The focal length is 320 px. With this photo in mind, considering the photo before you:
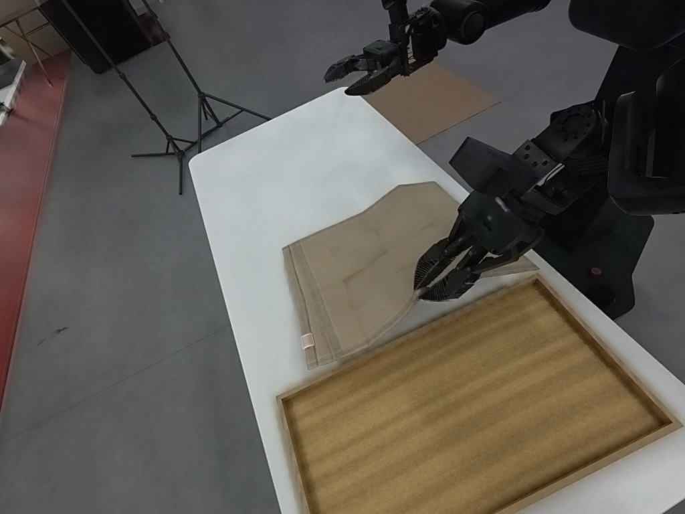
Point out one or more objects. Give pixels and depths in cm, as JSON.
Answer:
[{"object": "wooden tray wall", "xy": [664, 413], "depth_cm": 41.8}]

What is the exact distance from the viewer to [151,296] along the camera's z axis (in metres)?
1.808

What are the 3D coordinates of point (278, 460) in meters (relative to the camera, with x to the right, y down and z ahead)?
(-0.101, 0.322, 0.504)

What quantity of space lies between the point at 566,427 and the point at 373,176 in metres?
0.623

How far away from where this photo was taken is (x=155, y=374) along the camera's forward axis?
60.43 inches

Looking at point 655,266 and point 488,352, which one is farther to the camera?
point 655,266

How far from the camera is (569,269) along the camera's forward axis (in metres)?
1.042

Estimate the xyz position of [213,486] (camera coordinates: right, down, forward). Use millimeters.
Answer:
(-495, 877, 1221)

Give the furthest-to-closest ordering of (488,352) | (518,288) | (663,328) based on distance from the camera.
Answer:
1. (663,328)
2. (518,288)
3. (488,352)

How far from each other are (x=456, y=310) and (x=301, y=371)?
30.1 centimetres

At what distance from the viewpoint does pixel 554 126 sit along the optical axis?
299 millimetres

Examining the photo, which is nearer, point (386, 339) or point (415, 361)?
point (415, 361)

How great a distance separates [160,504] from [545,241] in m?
1.734

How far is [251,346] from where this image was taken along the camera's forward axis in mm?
623

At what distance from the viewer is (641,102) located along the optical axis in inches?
11.36

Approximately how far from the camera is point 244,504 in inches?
45.92

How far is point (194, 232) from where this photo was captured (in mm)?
2019

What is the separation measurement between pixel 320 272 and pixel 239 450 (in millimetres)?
1024
